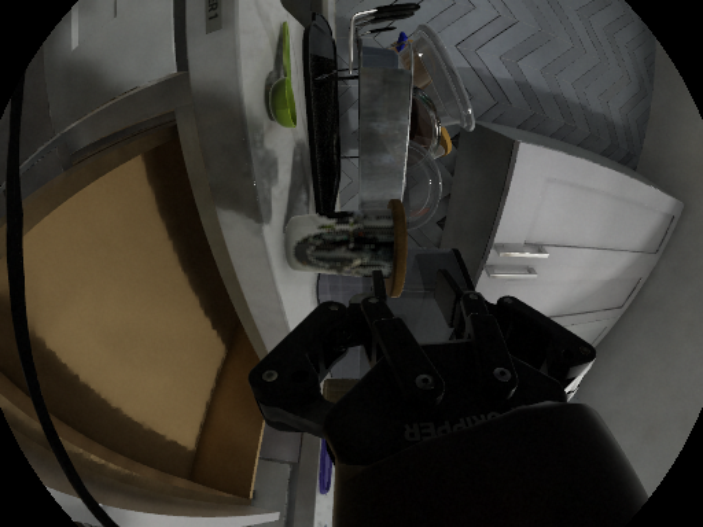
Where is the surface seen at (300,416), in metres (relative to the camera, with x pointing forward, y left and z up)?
(0.070, 0.016, -0.047)

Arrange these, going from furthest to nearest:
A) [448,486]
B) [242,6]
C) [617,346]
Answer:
[617,346] > [242,6] > [448,486]

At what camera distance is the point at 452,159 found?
28.87 inches

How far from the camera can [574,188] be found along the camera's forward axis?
0.430 meters

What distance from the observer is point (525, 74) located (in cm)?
52.5

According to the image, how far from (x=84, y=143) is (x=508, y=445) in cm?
37.1

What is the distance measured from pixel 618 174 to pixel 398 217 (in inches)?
26.31

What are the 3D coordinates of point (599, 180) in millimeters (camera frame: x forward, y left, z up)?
(397, -587, 197)

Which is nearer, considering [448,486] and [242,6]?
[448,486]

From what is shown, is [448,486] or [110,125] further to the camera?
[110,125]

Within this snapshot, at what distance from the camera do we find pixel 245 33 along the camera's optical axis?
0.104 metres

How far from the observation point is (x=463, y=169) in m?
0.680

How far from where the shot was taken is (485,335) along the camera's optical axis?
0.084 m

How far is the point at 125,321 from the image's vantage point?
22.8 centimetres

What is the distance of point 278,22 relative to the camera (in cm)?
14.7

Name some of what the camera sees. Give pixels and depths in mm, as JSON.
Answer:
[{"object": "dish rack", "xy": [390, 104], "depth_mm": 266}, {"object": "brown lid", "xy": [401, 233], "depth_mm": 210}, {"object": "cabinet door", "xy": [577, 214], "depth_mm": 469}, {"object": "green measuring spoon", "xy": [283, 92], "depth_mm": 147}, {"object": "clear plastic lid", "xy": [422, 161], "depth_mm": 325}, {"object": "cup", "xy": [313, 239], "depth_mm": 223}]

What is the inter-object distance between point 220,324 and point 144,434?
0.280 metres

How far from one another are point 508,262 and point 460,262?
0.227 m
